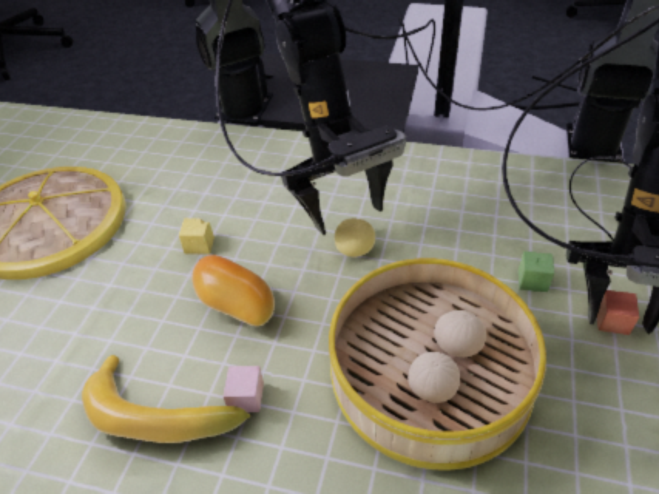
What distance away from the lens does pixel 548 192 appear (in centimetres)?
80.6

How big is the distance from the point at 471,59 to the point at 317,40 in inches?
30.78

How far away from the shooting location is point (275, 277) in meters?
0.718

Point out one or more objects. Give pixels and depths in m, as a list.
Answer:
- orange mango (241,290): 0.639 m
- yellow block (199,238): 0.733 m
- yellow rimmed steamer basket (473,446): 0.506 m
- yellow bun (354,244): 0.714 m
- yellow rimmed steamer lid (50,241): 0.751 m
- white bun (462,332): 0.567 m

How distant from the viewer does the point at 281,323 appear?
666mm

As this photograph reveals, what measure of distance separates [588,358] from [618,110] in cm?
39.0

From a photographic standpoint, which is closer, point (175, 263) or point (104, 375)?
point (104, 375)

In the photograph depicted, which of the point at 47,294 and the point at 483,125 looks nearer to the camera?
the point at 47,294

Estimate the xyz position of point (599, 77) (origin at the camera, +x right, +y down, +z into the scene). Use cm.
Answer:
(38.0, -23.7, 77.1)

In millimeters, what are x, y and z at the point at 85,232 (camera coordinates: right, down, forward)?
(-329, -20, 766)

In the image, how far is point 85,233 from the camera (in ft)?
2.509

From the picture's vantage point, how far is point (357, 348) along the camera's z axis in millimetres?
607

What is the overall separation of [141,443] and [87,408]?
0.064 m

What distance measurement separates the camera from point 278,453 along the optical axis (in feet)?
1.822

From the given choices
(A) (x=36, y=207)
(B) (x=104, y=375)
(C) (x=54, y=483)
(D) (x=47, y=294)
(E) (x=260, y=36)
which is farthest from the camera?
(E) (x=260, y=36)

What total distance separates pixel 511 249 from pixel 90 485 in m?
0.555

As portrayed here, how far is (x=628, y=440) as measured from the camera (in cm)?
54.2

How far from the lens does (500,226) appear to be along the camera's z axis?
2.501 ft
